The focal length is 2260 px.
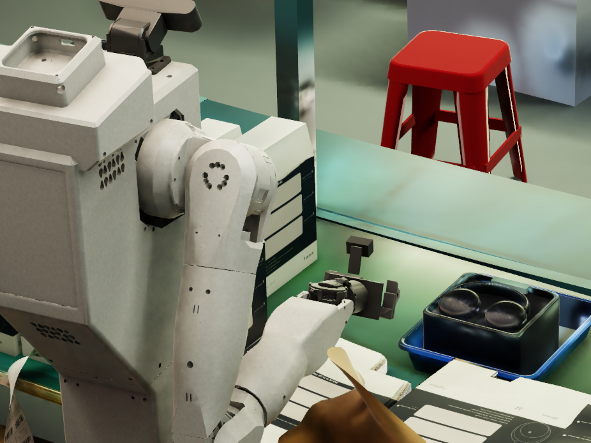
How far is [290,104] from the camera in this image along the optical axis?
15.420 feet

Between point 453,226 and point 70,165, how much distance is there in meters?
1.585

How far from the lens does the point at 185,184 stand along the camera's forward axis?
348.3 centimetres

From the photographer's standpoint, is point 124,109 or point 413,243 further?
point 413,243

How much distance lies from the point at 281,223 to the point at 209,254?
1.067 metres

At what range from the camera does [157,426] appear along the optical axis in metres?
3.692

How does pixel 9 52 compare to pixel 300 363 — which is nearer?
pixel 9 52

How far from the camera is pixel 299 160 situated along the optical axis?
177.62 inches

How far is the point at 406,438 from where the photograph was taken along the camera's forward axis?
11.490 feet

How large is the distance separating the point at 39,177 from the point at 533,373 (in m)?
1.231

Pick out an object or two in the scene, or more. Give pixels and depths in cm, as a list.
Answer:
- black headphones (463, 307): 418.3 cm
- white barcode label strip (20, 440): 425.9 cm

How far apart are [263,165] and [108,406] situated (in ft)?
1.723

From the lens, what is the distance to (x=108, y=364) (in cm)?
358.2

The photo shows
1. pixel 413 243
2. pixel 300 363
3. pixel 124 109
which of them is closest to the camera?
pixel 124 109

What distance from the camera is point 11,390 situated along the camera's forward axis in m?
4.207

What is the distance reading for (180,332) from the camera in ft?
11.346

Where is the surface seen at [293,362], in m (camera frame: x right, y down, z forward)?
(-0.003, 0.228, 3.665)

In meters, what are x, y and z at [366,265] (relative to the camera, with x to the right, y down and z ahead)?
(0.146, 0.091, 4.623)
